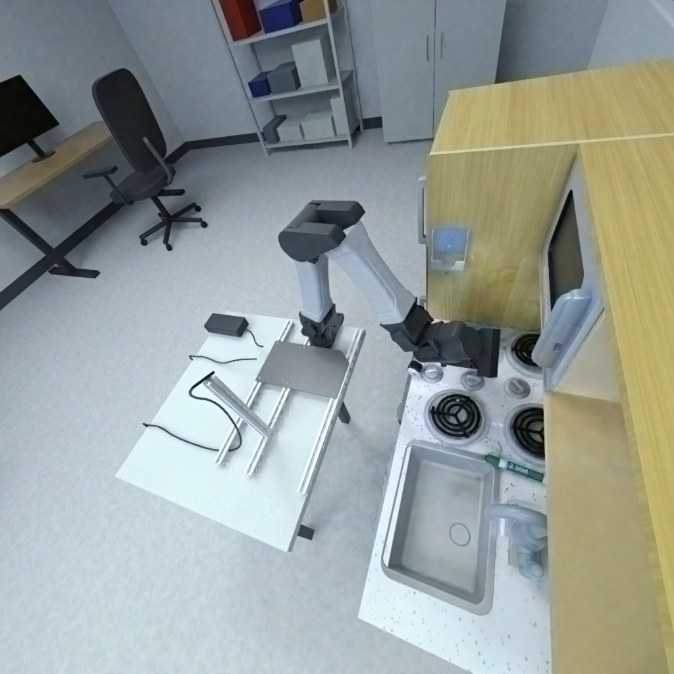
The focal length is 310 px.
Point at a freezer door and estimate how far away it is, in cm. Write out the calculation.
Location: (421, 236)
Edge pixels: (421, 176), (421, 244)
Apparent span = 244 − 176 = 68 px
Real span ≈ 16.2 cm
Depth = focal length × real span ÷ apparent span = 310 × 16.2 ÷ 68 = 73.9 cm
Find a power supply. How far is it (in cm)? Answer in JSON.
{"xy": [232, 326], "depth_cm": 93.7}
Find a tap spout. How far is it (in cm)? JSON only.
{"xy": [504, 511], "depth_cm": 43.5}
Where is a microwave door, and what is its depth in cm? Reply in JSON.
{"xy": [565, 322], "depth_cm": 38.3}
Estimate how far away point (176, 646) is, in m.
1.056
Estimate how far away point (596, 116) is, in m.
0.504
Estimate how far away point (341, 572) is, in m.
1.079
